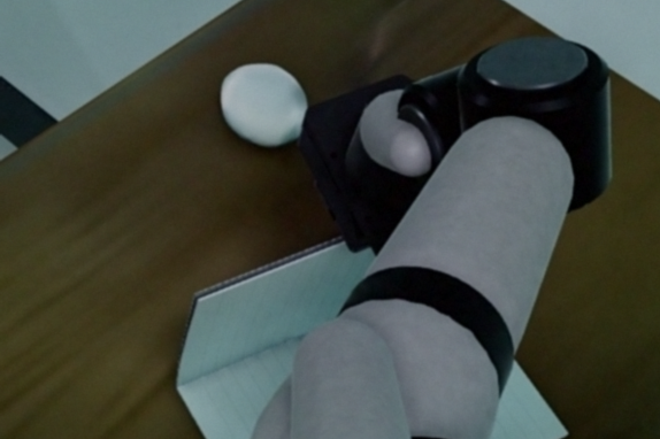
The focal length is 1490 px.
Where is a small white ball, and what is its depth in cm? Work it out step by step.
Position in the image: (266, 114)
Opposite edges: (263, 64), (263, 145)
Apparent span = 145 - 64 = 81 px
Real span ≈ 5.9 cm
Depth = focal length × real span / apparent span = 1490 × 5.9 / 81 = 108.5 cm
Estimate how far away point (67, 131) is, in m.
1.103
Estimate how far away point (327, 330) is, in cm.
46.1
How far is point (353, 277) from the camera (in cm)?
94.8
